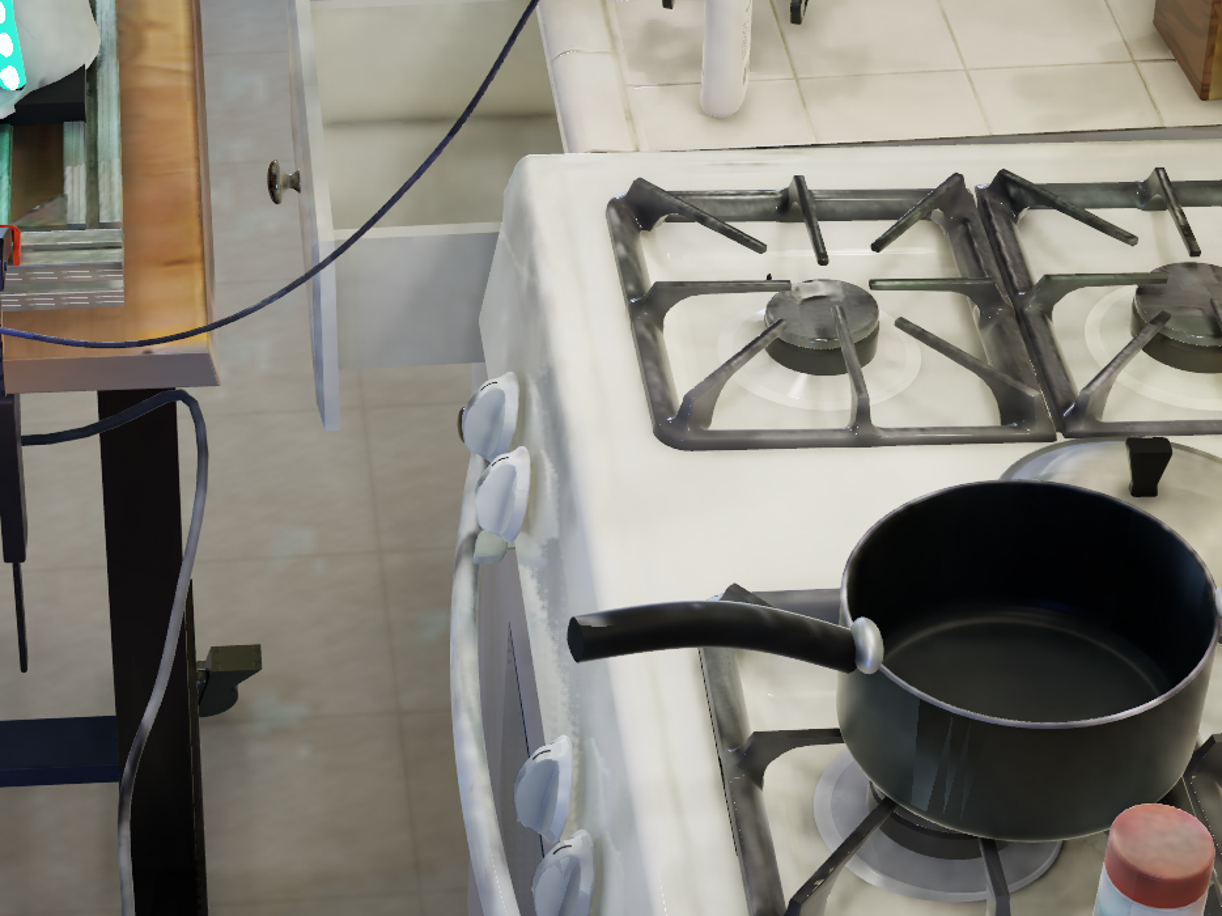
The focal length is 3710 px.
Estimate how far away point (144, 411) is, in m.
2.436
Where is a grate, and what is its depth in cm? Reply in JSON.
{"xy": [1029, 302], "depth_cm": 220.4}
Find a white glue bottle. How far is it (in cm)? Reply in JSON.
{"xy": [730, 77], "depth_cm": 234.7}
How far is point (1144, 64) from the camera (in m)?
2.418
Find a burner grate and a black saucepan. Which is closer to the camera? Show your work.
Burner grate: pixel (977, 275), depth ≈ 223.4 cm
Black saucepan: pixel (1059, 686), depth ≈ 187.1 cm
Depths: 187.1 < 223.4
Answer: black saucepan
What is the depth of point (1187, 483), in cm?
204.0
